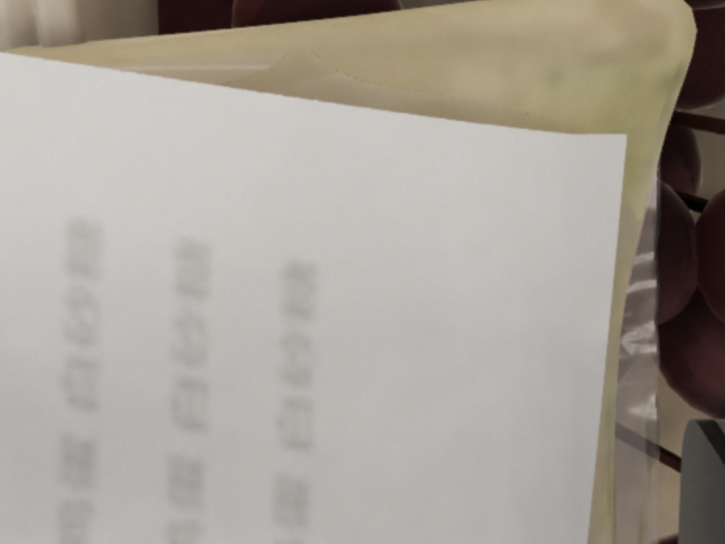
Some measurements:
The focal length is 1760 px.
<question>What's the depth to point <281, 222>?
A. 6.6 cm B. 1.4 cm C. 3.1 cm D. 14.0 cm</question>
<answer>D</answer>
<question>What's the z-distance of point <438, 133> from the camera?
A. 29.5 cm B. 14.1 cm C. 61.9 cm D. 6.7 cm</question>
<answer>B</answer>
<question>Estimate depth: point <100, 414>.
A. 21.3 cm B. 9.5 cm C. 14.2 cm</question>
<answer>C</answer>
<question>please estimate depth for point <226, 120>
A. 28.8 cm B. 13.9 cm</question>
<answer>B</answer>
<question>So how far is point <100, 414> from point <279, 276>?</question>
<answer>1.8 cm</answer>
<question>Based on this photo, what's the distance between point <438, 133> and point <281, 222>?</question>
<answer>1.4 cm</answer>
